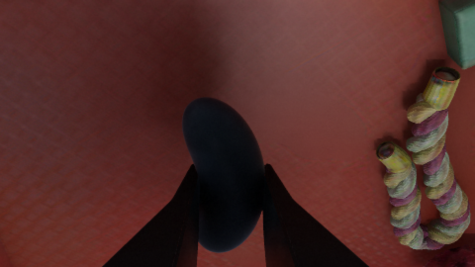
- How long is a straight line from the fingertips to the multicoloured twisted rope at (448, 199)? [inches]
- 5.7 inches.
